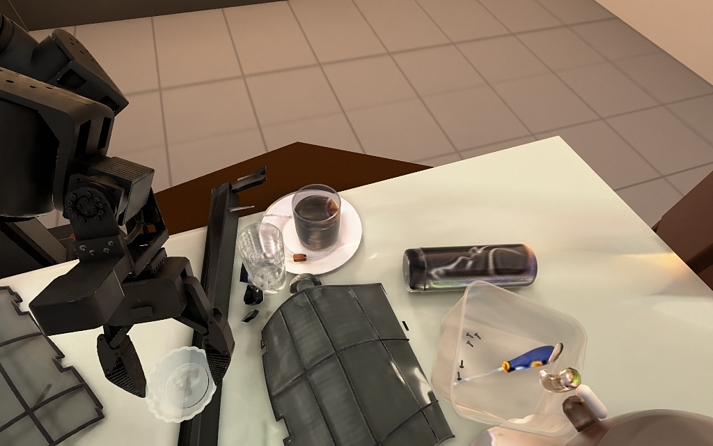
Which object, the dark glass cup near [318, 219] or the dark grey gridded panel near [356, 383], has more distance to the camera? Answer: My answer is the dark glass cup.
What's the z-distance of the clear drinking glass near [262, 251] from the camera? Answer: About 65.5 centimeters.
Which of these is closer to the viewer: the black cylinder near [478, 258] or the small clear dish near [177, 391]? Answer: The small clear dish is closer to the camera.
Between the long black plastic strip near [212, 274] and the small clear dish near [177, 391], how far is it? Answer: Best guess: 20.1 centimeters.
